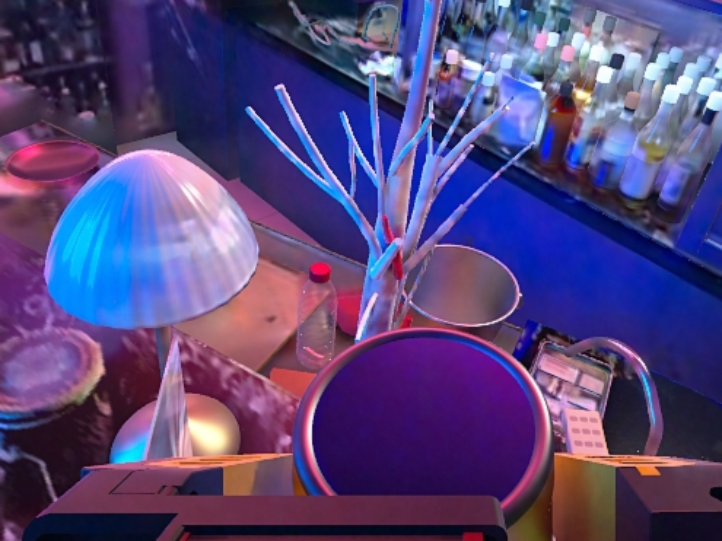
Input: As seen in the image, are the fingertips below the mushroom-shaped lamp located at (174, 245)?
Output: Yes
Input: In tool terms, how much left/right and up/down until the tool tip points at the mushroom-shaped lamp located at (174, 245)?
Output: Left by 0.165 m, up by 0.044 m
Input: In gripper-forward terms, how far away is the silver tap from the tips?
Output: About 0.320 m
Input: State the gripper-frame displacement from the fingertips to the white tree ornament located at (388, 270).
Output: Left by 0.028 m, up by 0.026 m, forward by 0.243 m
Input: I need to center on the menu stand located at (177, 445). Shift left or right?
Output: Left
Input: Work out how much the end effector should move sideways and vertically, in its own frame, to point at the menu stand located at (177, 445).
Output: Left by 0.175 m, down by 0.097 m
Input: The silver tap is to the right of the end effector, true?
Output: Yes
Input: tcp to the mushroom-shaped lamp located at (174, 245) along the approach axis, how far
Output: About 0.225 m
